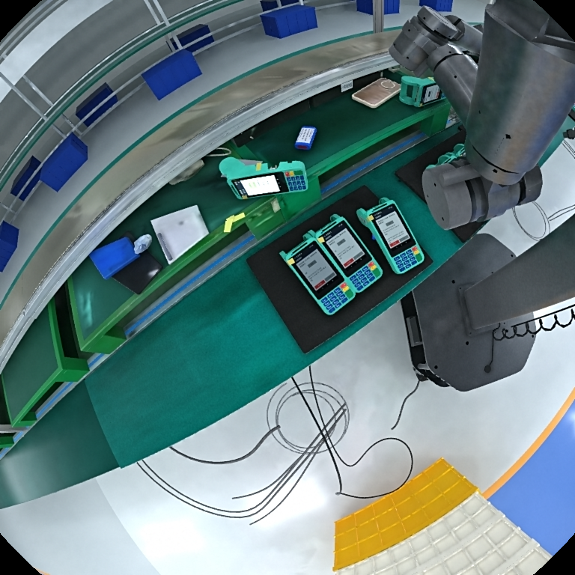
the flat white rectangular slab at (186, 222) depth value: 0.532m
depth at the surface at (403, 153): 0.615m
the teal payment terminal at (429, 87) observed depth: 0.465m
